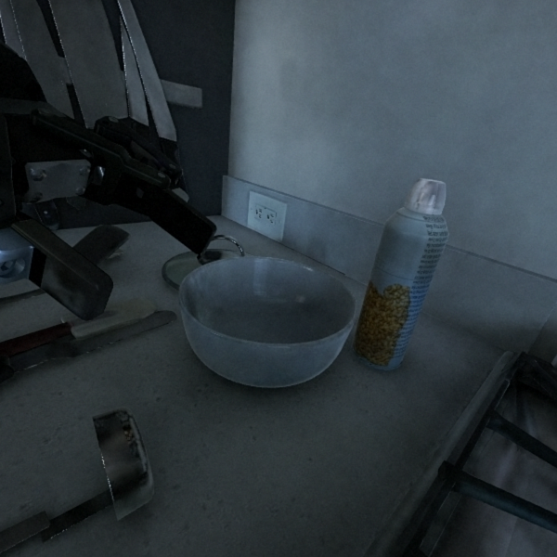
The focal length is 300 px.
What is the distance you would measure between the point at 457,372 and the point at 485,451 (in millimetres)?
107

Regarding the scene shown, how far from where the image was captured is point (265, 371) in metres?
0.248

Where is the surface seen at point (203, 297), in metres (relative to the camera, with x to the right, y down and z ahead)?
(-0.086, 0.022, 0.353)

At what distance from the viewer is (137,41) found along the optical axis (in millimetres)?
531

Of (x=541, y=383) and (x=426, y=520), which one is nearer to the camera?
(x=426, y=520)

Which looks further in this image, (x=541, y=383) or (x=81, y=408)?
(x=541, y=383)

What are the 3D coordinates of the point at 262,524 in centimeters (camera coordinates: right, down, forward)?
(-1.0, 14.9, 18.3)

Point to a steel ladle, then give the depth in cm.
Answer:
[137, 479], 15.9 cm

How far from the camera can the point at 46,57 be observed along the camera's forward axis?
0.467m

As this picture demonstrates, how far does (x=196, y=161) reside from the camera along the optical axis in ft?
2.291

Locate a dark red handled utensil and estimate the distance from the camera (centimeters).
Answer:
(126, 313), 35.1 centimeters

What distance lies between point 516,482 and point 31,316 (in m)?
0.501

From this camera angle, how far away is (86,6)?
0.476 m

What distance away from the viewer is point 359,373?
312 millimetres

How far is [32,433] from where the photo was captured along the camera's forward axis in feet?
0.716

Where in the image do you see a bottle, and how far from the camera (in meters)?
(416, 239), 0.259 meters

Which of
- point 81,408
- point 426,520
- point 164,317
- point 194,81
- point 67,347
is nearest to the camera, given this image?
point 426,520

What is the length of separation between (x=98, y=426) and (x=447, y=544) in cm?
21.8

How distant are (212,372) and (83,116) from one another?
50.9cm

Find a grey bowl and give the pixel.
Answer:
[261, 321]

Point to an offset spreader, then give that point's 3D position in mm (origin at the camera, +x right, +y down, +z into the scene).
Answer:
[0,367], at (-225, 72, 250)

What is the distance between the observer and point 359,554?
0.174 meters
